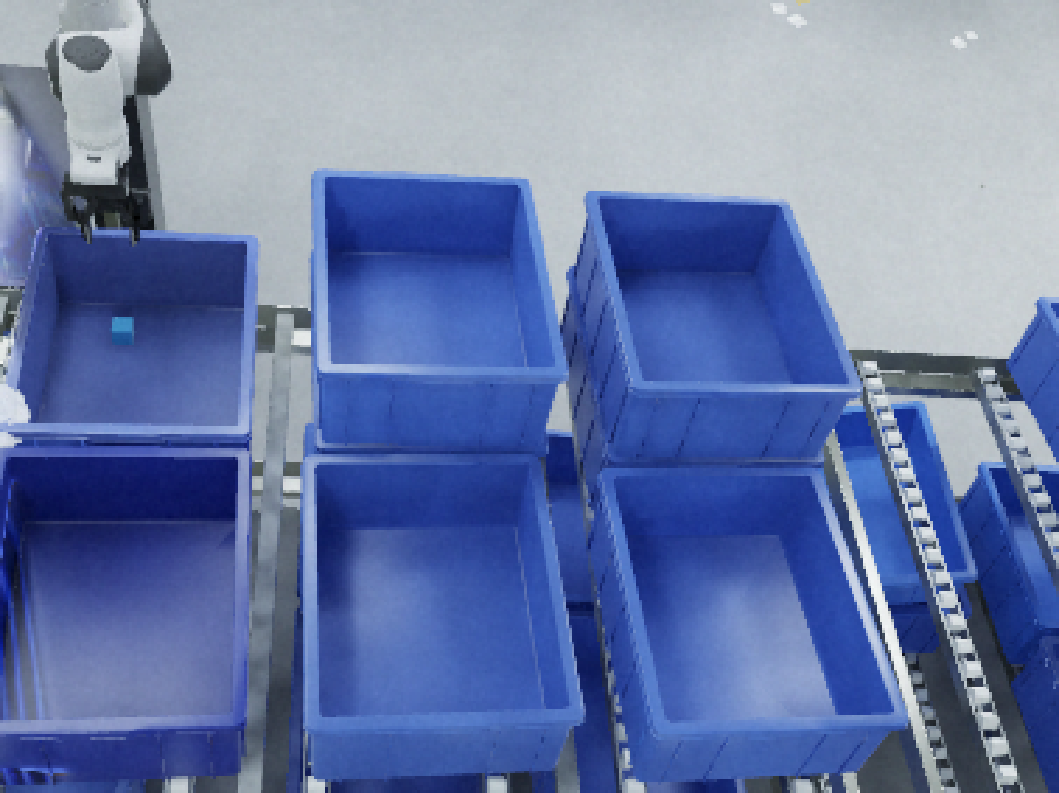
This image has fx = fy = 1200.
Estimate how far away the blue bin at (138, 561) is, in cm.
173.2
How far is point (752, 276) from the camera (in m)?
2.226
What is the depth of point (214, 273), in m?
2.153
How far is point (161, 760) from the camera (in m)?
1.596
